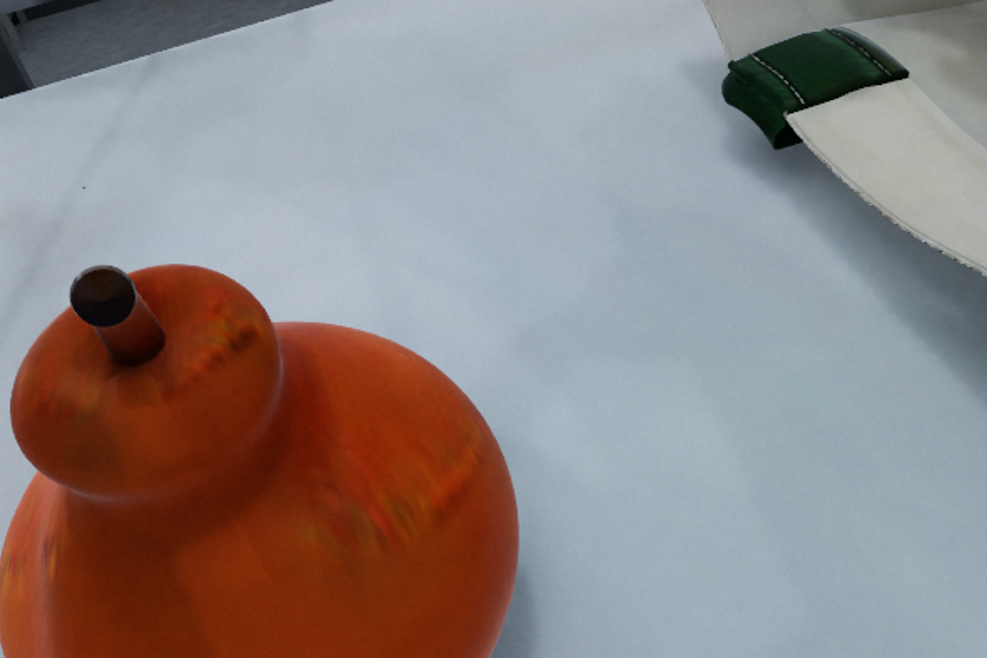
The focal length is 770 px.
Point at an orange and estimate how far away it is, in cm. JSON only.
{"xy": [231, 630], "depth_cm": 9.0}
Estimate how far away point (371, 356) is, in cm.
12.3
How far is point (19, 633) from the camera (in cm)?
11.1
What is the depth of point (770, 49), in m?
0.233
